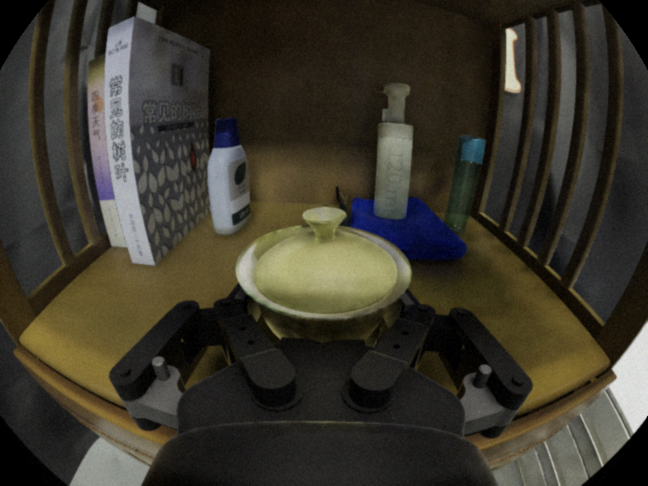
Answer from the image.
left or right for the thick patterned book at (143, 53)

Left, no doubt.

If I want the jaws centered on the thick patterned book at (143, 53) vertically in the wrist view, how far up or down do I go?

Approximately 19.8 cm up.

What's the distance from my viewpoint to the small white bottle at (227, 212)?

27.4 cm.

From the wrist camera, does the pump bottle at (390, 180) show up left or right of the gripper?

Right, I think.

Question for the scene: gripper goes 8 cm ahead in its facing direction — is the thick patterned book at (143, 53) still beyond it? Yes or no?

No.

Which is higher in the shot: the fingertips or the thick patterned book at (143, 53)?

The thick patterned book at (143, 53) is higher in the shot.

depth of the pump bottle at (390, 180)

Looks like 30.6 cm.

